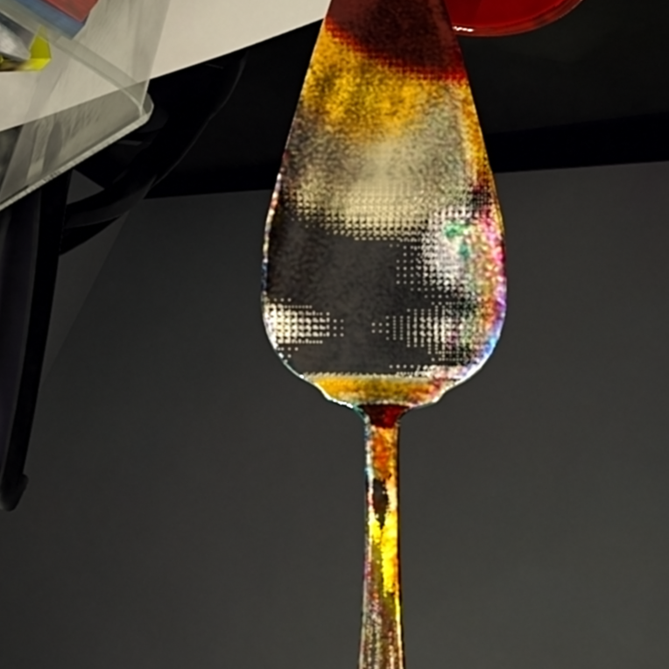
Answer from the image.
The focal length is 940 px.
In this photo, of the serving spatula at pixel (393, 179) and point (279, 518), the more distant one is point (279, 518).
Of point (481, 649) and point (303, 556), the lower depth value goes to point (481, 649).
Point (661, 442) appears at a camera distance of 4.7 feet.
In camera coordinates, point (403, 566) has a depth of 5.5 feet.
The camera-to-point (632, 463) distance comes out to 4.7 feet.
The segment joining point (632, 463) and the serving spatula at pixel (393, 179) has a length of 4.4 feet.
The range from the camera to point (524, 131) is 6.5 feet.
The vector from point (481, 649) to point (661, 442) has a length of 1.4 feet.
